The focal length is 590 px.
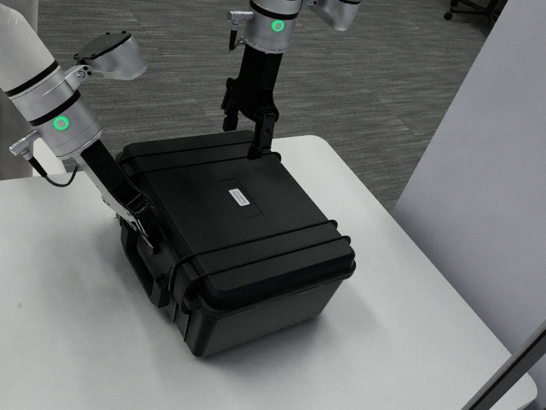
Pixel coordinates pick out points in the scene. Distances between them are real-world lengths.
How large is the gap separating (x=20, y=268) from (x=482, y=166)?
66.2 centimetres

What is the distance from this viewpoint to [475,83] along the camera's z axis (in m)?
0.880

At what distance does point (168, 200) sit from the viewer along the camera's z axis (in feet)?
2.286

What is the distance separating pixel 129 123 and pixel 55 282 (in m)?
1.593

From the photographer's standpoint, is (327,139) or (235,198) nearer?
(235,198)

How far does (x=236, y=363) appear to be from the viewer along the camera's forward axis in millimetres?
709

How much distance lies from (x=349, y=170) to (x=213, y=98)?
155.9 centimetres

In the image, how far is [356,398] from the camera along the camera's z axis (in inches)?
28.38

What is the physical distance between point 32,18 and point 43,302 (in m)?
0.544

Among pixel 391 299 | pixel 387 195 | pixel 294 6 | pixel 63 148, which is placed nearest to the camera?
pixel 63 148

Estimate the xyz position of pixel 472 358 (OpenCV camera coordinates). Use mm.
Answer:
(281, 217, 824)

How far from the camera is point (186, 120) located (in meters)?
2.363

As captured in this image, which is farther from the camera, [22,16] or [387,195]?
[387,195]

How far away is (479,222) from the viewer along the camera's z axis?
0.910 metres

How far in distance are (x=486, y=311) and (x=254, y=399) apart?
0.436 metres

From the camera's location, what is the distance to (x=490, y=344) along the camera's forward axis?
33.62 inches

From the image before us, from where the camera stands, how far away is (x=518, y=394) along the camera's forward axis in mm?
798

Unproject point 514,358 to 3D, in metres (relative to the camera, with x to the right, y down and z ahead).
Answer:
(0.166, 0.105, 0.398)

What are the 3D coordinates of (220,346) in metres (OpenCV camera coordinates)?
(-0.062, 0.168, 0.699)

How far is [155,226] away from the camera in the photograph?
0.662 metres

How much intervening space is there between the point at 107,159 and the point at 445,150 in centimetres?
56.2

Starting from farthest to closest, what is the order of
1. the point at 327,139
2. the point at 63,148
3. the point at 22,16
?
the point at 327,139
the point at 63,148
the point at 22,16

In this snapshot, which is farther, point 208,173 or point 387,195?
point 387,195
